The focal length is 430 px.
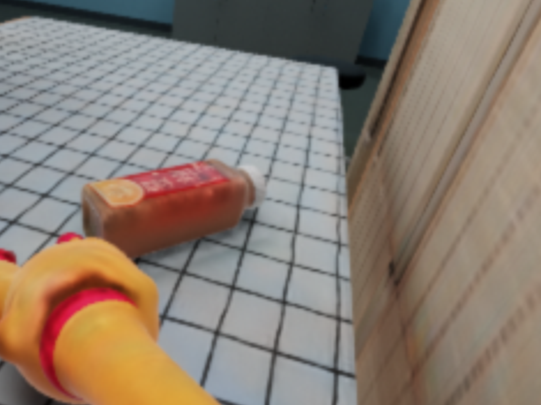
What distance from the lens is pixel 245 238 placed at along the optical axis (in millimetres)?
387

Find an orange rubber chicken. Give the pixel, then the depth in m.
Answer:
[35,309], 0.156 m

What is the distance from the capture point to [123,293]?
0.544 ft

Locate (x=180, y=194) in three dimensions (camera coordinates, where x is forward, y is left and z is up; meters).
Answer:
(0.328, 0.072, 0.007)

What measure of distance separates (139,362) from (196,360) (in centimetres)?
15.7

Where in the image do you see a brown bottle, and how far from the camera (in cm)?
(139, 215), 30.4 cm

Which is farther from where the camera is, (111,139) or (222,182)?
(111,139)

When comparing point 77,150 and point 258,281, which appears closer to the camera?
point 258,281

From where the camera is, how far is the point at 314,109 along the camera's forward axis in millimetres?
716

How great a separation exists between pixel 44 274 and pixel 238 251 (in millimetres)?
211

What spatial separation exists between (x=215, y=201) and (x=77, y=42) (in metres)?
0.656

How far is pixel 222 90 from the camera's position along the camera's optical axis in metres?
0.714

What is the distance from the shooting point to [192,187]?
0.339 m

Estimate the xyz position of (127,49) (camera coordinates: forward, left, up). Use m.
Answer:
(0.827, 0.290, 0.308)

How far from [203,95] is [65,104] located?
0.217 meters

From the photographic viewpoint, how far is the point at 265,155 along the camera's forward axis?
21.21 inches

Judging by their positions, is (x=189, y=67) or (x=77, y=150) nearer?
(x=77, y=150)

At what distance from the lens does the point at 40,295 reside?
159 mm

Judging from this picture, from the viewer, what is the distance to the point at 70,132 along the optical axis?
1.595ft
